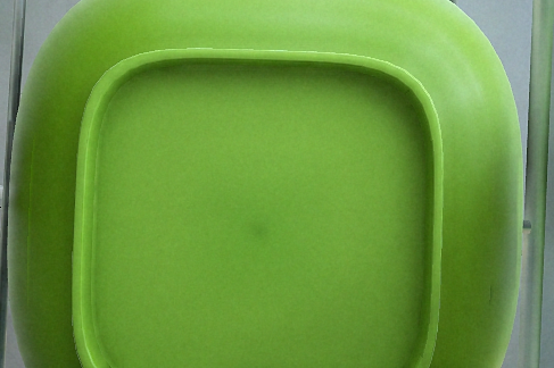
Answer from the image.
the wire shelf at (551,25) offset from gripper (L/R) (inches; use signs: + is left)	-1.9
end effector tip to the spot at (23,101) distance (inches)	1.7
fingertips to the wire shelf at (551,25) along approach axis (inches)	1.2
vertical aim offset for the wire shelf at (551,25), gripper frame (inches; positive means down)	-0.4
